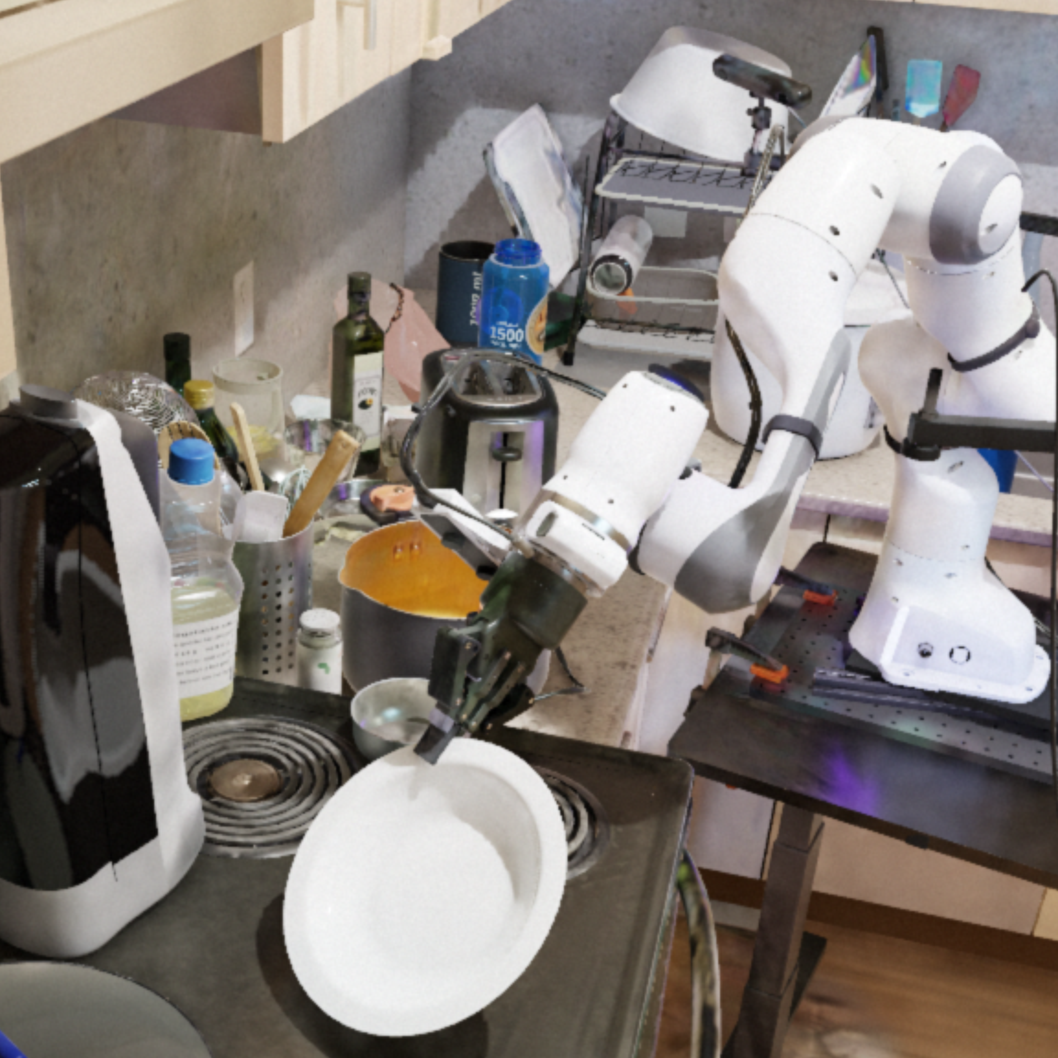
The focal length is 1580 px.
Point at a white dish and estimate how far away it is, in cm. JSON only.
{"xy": [427, 908], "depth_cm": 119.7}
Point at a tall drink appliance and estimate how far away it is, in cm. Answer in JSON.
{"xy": [98, 728], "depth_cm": 116.8}
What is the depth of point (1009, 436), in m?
1.211
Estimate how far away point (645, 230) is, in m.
2.615
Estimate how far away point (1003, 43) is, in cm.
239.8
